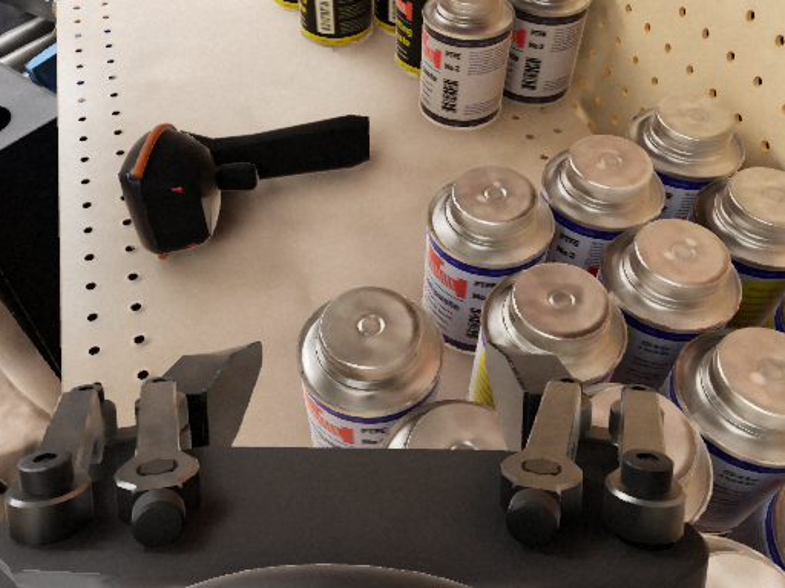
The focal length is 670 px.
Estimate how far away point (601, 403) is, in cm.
26.4
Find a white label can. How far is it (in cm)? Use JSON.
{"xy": [457, 37], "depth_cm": 46.7}
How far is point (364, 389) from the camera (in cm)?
28.2
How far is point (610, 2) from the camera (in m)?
0.493
